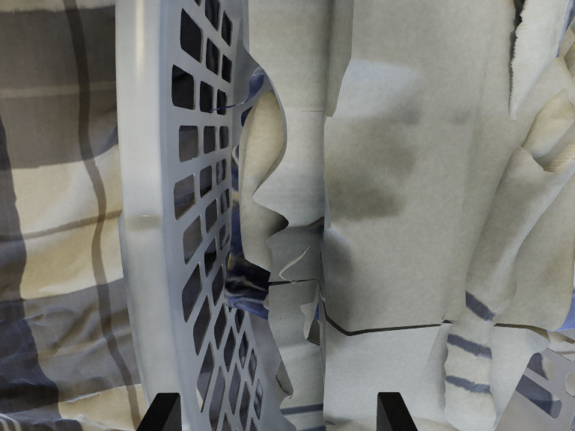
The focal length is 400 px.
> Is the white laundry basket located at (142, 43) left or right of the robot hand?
left
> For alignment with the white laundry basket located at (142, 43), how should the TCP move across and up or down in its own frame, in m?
left 0.066 metres and up 0.136 metres
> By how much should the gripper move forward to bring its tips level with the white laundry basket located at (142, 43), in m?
approximately 0.076 metres
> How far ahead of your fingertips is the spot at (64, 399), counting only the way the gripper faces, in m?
approximately 0.302 metres
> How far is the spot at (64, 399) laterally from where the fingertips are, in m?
left 0.257 metres
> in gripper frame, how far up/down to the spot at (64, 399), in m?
down 0.202 metres
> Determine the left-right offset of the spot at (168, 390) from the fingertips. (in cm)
left 6.4 centimetres
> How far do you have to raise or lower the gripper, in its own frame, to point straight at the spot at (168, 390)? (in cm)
down 4.8 centimetres
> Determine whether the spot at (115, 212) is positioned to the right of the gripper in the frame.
no
